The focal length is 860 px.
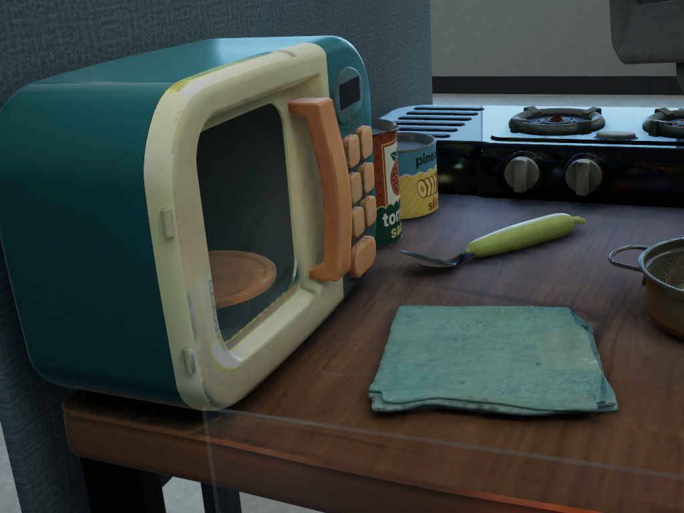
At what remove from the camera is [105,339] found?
38.4 cm

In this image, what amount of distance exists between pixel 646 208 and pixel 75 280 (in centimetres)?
45.1

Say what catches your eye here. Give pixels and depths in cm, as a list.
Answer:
- round metal container [668,276]: 50.0 cm
- spoon [525,236]: 58.1 cm
- light blue folded cloth [489,359]: 42.7 cm

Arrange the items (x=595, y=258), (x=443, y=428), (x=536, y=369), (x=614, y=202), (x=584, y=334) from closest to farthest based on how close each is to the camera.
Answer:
1. (x=443, y=428)
2. (x=536, y=369)
3. (x=584, y=334)
4. (x=595, y=258)
5. (x=614, y=202)

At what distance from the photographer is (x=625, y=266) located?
0.479 m

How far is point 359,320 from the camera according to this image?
499 millimetres

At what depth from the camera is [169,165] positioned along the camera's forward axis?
342 mm

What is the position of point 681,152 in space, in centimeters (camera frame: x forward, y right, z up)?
(63.9, 25.3, 7.7)

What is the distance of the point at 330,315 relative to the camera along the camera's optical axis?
1.665 feet

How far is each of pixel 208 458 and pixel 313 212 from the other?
0.520 ft

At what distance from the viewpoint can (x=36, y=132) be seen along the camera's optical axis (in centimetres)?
36.7

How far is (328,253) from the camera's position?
18.76 inches

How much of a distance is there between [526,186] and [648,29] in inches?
6.11

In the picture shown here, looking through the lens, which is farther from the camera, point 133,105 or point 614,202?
point 614,202

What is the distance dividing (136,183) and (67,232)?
46 mm

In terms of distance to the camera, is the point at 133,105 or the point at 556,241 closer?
the point at 133,105

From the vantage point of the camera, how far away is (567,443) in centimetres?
36.7

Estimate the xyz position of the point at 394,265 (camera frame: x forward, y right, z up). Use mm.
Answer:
(578, 35, -6)
